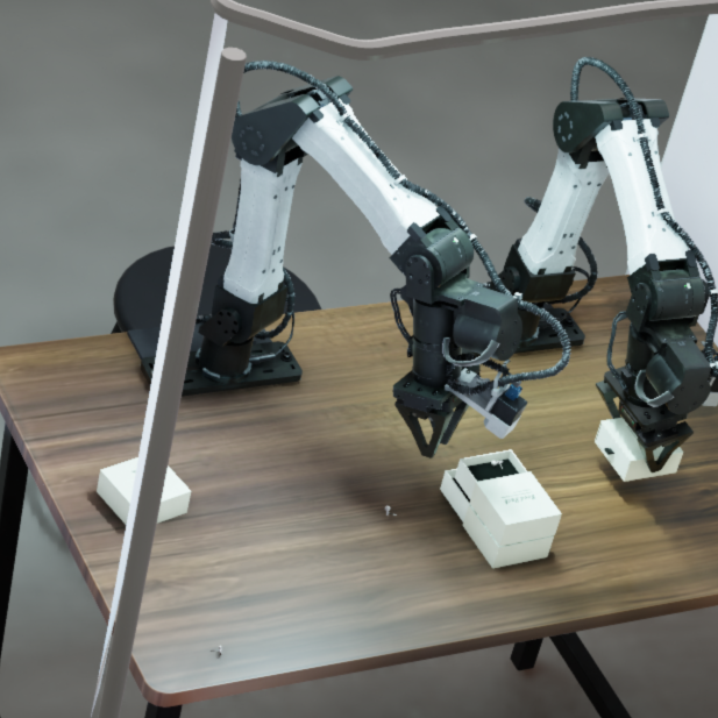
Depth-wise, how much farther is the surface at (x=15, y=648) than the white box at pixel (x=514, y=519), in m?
0.80
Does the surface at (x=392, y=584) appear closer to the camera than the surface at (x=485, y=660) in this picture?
Yes
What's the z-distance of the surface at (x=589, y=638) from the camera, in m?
3.99
